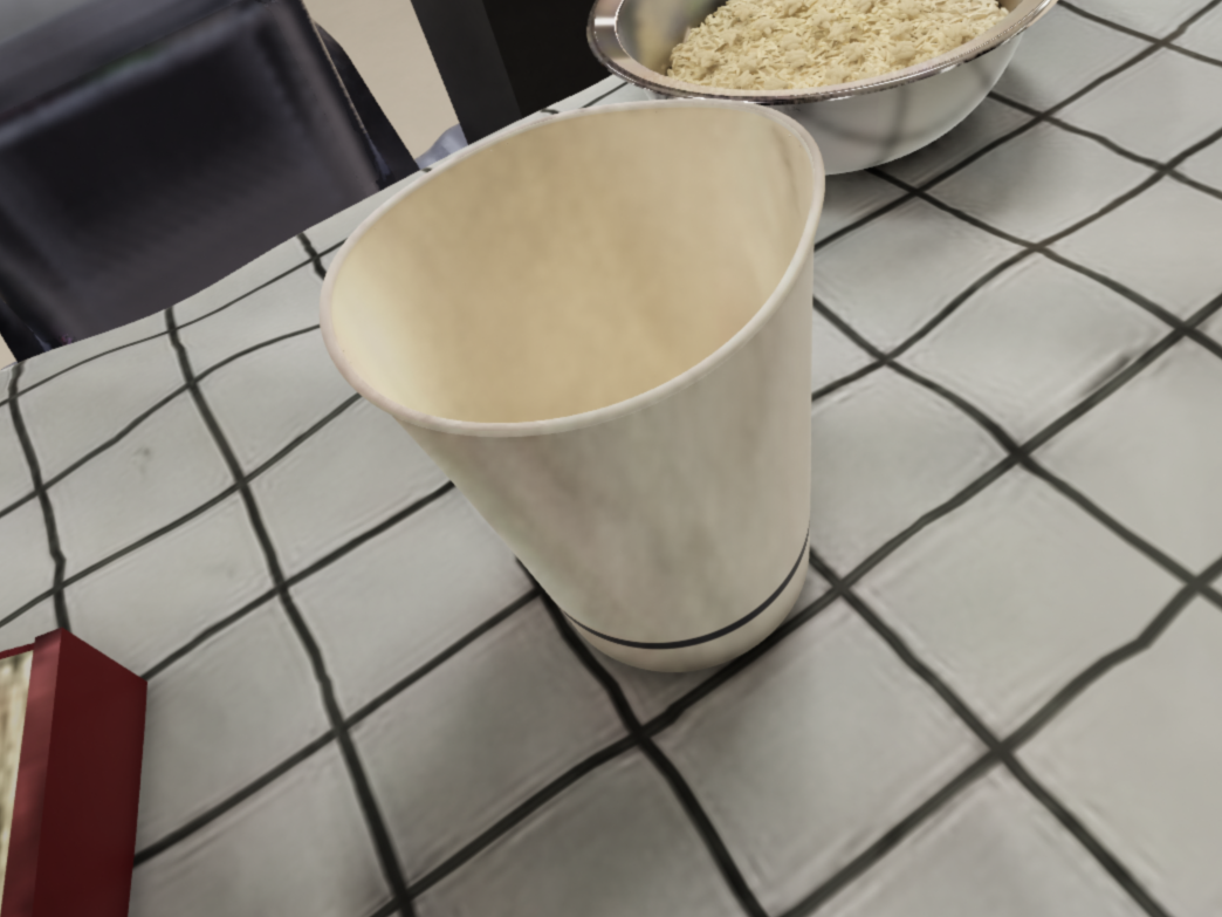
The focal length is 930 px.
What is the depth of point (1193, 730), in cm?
15.0
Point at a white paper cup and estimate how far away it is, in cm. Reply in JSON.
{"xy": [602, 284], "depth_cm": 18.4}
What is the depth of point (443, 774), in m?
0.172
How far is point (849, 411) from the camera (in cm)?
20.5
